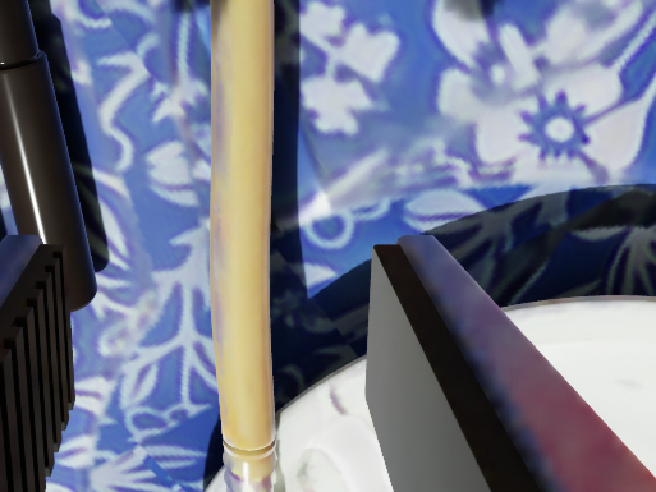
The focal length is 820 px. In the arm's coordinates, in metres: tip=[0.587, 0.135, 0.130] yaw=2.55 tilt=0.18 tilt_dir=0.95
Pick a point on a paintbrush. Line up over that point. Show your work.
Paintbrush: at (249, 284)
Where the gripper would land: (223, 184)
Gap right in the image ≈ 0.005 m
Gap up in the image ≈ -0.016 m
Image right, in the arm's axes = (cos(yaw), sin(yaw)) = (cos(2.55), sin(2.55)) = (-0.830, 0.558)
Image up, in the arm's axes = (-sin(yaw), cos(yaw)) = (-0.558, -0.830)
Move = gap right × image right + gap up × image up = 0.005 × (-0.830, 0.558) + (-0.016) × (-0.558, -0.830) = (0.005, 0.016) m
Target = tip + move = (0.587, 0.135) + (0.005, 0.016) = (0.592, 0.151) m
Distance to move = √(0.005² + 0.016²) = 0.017 m
Lined up before moving (within 0.02 m)? 0.017 < 0.02, so yes
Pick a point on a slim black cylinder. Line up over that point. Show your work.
Slim black cylinder: at (55, 220)
Where the gripper would land: (223, 184)
Gap right in the image ≈ -0.030 m
Gap up in the image ≈ -0.011 m
Image right, in the arm's axes = (cos(yaw), sin(yaw)) = (cos(2.55), sin(2.55)) = (-0.830, 0.558)
Image up, in the arm's axes = (-sin(yaw), cos(yaw)) = (-0.558, -0.830)
Move = gap right × image right + gap up × image up = -0.030 × (-0.830, 0.558) + (-0.011) × (-0.558, -0.830) = (0.031, -0.008) m
Target = tip + move = (0.587, 0.135) + (0.031, -0.008) = (0.618, 0.127) m
Distance to move = √(0.031² + (-0.008)²) = 0.032 m
Lined up before moving (within 0.02 m)? 0.032 ≥ 0.02, so no
